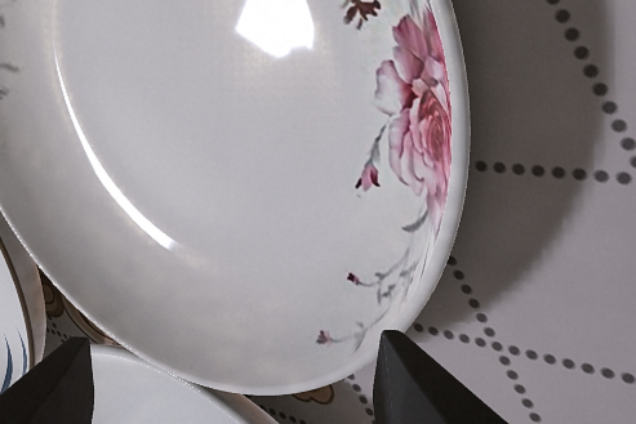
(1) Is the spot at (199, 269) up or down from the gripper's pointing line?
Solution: down
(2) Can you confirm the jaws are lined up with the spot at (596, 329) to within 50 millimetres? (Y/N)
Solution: N.
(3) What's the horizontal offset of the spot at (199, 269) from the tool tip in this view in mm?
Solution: left by 15
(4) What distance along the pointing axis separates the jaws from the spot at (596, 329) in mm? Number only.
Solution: 63
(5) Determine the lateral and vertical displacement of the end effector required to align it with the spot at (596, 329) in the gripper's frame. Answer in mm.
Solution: right by 96, then down by 44
